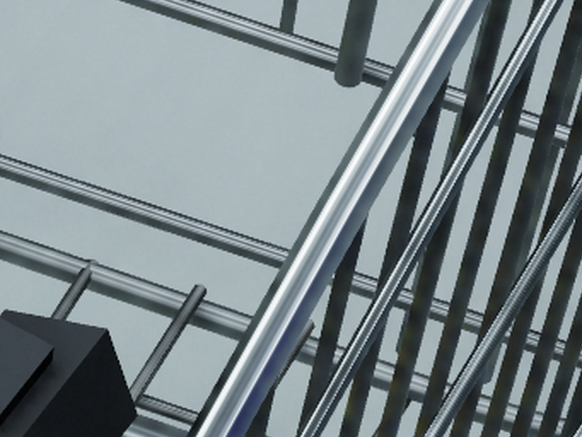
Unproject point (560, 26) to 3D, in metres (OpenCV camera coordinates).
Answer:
(0.088, -0.062, 2.296)

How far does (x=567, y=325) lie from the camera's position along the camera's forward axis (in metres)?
2.21

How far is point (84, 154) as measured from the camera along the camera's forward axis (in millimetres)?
2245

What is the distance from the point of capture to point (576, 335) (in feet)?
4.85

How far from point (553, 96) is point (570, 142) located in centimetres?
3.9

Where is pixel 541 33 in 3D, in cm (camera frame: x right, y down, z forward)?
(4.6, -3.4, 129.7)

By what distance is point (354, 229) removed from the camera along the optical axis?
1.21 m

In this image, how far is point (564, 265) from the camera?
1439 mm

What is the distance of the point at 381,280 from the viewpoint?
1.28m

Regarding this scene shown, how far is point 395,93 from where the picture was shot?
48.10 inches

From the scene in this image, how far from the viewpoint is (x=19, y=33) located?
2278mm

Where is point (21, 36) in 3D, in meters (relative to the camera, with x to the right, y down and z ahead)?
(-0.087, -0.059, 2.277)

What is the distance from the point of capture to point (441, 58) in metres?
1.23
